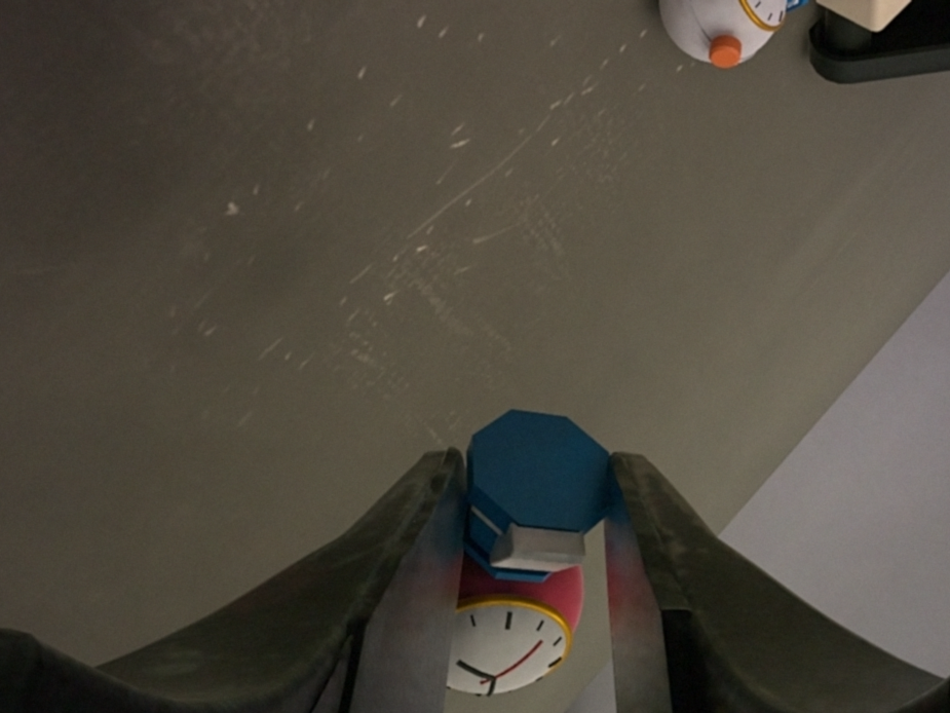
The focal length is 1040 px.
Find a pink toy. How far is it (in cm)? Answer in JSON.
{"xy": [543, 515], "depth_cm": 13.5}
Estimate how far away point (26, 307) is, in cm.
18.1
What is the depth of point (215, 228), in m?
0.20
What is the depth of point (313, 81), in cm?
19.6
